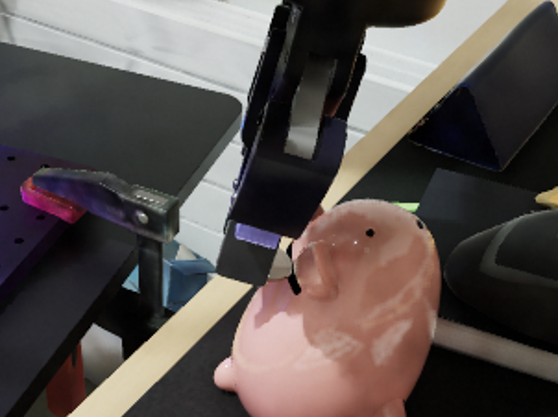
**Question:** Which is farther out, pixel (39,85) or pixel (263,28)?
**Answer:** Pixel (263,28).

**Question:** Which is farther out, pixel (47,216) or pixel (302,144)?
**Answer:** Pixel (47,216).

**Question:** Which is farther out, pixel (368,181) or pixel (91,111)?
**Answer:** Pixel (91,111).

**Question:** Which is farther out, pixel (169,358) or the dark triangular case at (518,91)?
**Answer:** The dark triangular case at (518,91).

